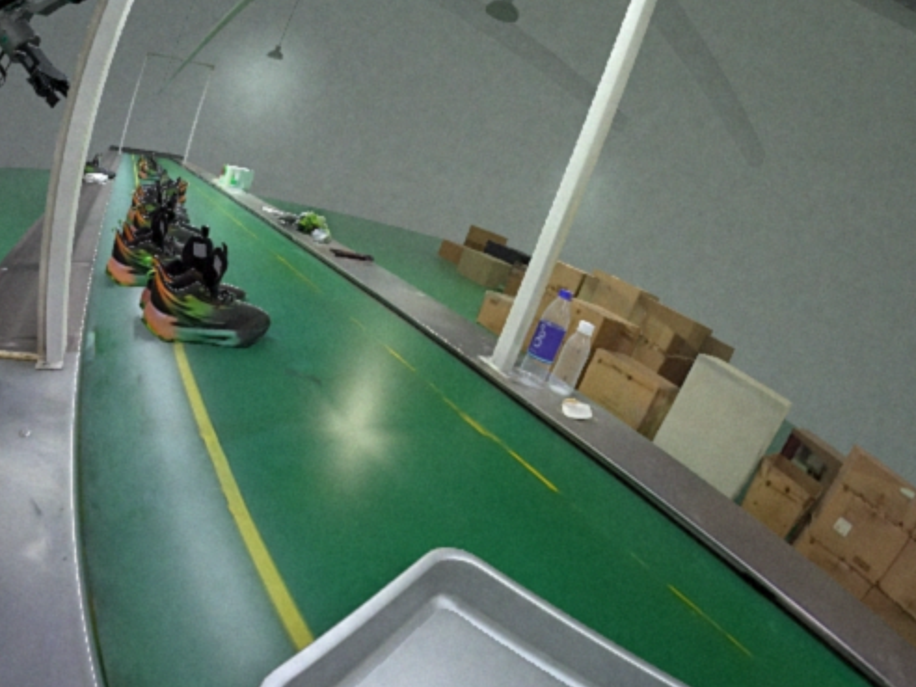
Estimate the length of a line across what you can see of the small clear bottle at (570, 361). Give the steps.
True size ≈ 18.0 cm
Edges: (556, 392), (589, 322)
Size in pixels = √((589 − 556)² + (392 − 322)²) = 77 px
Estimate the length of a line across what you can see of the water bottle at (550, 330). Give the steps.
True size ≈ 23.0 cm
Edges: (527, 384), (568, 290)
Size in pixels = √((568 − 527)² + (384 − 290)²) = 103 px
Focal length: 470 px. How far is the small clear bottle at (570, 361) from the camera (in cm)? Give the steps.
Distance = focal length × true size / size in pixels = 470 × 18.0 / 77 = 109.9 cm
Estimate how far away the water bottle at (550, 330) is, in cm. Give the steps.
Distance = focal length × true size / size in pixels = 470 × 23.0 / 103 = 105.0 cm
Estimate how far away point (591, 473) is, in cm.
80.7
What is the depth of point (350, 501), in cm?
52.0
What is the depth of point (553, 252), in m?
0.967
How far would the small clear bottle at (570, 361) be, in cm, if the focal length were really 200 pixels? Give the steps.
Distance = focal length × true size / size in pixels = 200 × 18.0 / 77 = 46.8 cm
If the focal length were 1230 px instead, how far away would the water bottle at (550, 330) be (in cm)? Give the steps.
Distance = focal length × true size / size in pixels = 1230 × 23.0 / 103 = 274.7 cm
